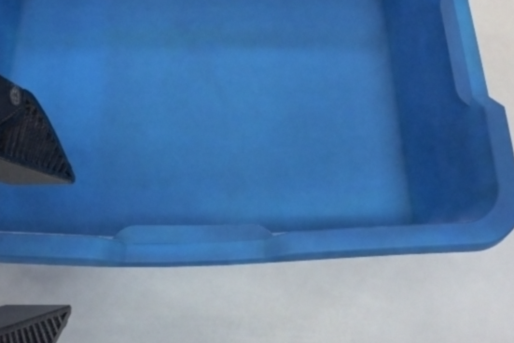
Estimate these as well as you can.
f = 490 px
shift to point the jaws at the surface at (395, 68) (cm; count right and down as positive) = (17, -12)
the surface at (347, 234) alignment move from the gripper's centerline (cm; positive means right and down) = (12, 0)
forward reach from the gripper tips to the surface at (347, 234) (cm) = 5
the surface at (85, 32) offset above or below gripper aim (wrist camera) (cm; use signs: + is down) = -15
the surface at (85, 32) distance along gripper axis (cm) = 14
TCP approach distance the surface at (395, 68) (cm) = 15
